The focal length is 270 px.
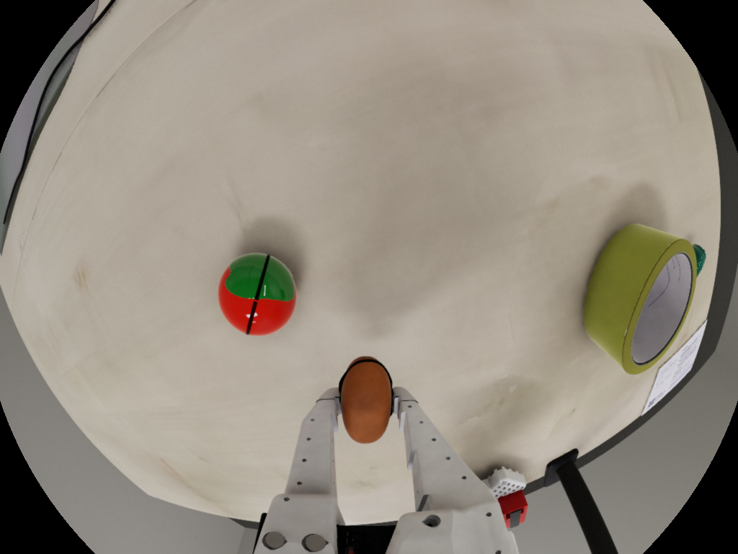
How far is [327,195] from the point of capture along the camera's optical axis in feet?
0.416

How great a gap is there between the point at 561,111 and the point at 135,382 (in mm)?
409

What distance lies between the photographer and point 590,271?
136 mm

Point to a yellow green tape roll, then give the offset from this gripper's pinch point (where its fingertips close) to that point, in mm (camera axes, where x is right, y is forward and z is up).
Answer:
(654, 297), offset (236, 10, 38)

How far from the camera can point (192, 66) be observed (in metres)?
0.098

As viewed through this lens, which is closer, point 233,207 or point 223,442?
point 233,207

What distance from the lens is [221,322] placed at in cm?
15.4

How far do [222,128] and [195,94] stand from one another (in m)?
0.033

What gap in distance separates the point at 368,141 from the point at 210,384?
0.203 m

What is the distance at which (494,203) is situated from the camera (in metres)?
0.125

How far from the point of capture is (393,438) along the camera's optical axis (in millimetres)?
187

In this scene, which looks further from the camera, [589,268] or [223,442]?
[223,442]

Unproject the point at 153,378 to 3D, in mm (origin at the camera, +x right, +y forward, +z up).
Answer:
(-198, 179, -93)

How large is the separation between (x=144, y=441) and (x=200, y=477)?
9.6 centimetres

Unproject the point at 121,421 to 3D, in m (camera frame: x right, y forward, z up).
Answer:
(-0.349, 0.222, -0.204)

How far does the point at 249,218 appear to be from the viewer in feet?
0.429

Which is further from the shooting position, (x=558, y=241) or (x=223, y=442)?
(x=223, y=442)

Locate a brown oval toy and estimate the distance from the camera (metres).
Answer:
[362, 416], 0.100 metres

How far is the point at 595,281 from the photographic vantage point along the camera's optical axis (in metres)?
0.130
